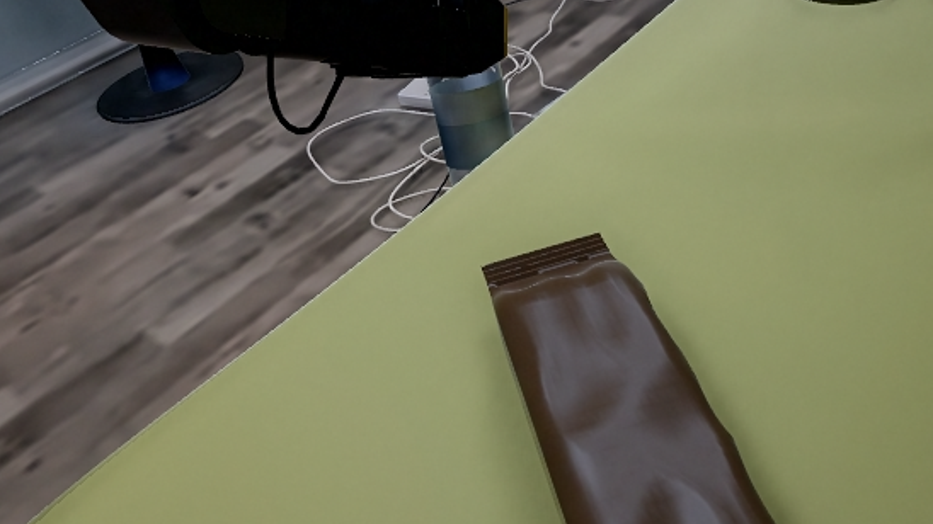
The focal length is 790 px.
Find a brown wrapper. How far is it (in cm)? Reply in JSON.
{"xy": [586, 349], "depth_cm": 20.4}
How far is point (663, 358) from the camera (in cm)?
19.7
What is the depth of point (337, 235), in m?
1.63
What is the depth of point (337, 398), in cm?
24.7
